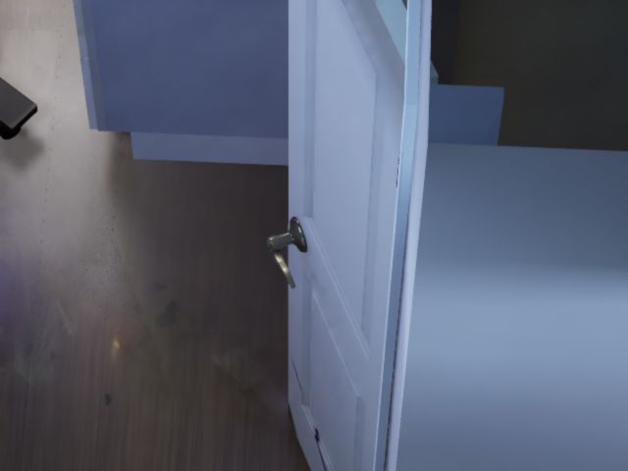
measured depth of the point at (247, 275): 543 centimeters
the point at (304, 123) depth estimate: 405 centimeters
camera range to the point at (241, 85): 526 centimeters
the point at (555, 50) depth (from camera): 494 centimeters
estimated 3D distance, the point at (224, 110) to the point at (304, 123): 132 centimeters
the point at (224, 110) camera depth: 536 centimeters
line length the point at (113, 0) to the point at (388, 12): 176 centimeters
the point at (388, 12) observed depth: 332 centimeters
